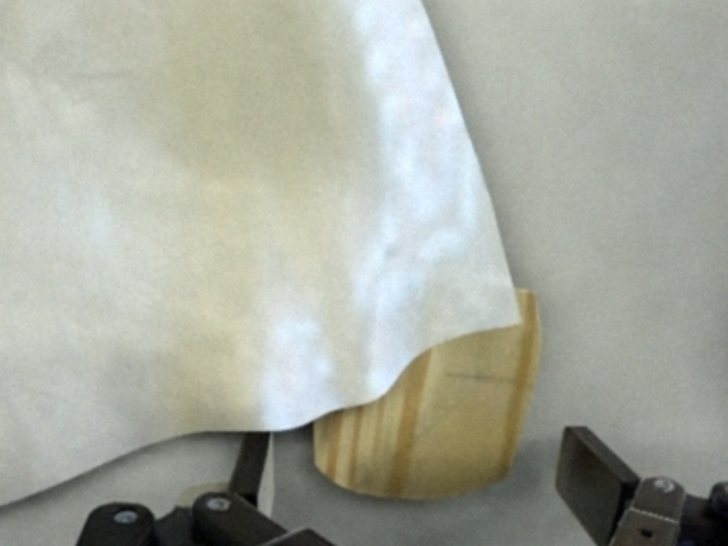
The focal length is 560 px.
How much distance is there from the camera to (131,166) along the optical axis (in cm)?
14.7

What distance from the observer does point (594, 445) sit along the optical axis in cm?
13.9

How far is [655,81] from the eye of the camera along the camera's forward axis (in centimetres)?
15.6

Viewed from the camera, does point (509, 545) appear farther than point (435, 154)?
Yes

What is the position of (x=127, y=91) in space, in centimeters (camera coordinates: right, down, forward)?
(-6.5, -5.2, 14.3)

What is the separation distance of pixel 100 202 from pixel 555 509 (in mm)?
175

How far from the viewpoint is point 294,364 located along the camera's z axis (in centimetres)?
14.1

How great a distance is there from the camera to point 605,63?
0.15 metres

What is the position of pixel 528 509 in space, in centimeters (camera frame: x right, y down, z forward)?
(5.7, 7.9, 17.3)

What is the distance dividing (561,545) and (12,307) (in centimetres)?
19.9

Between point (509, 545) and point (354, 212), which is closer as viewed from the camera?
point (354, 212)

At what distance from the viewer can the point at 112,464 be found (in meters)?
0.16

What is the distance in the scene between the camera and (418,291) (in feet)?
0.49

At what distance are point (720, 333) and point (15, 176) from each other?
0.766 feet

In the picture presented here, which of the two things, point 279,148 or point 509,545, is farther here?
point 509,545

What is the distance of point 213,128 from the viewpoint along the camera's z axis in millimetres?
143
